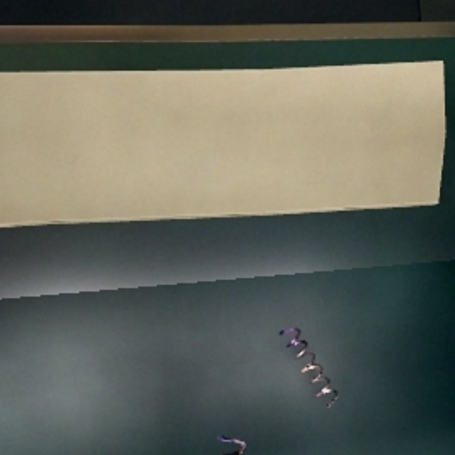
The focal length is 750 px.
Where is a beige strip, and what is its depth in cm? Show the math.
Location: (371, 144)
Edge pixels: (80, 71), (82, 222)
Size in pixels = sqrt((82 - 80)^2 + (222 - 71)^2) = 151 px
True size: about 4.0 cm
Depth = focal length * true size / size in pixels = 750 * 4.0 / 151 = 19.9 cm
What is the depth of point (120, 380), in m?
0.20
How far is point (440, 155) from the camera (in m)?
0.22
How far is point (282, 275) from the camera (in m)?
0.22
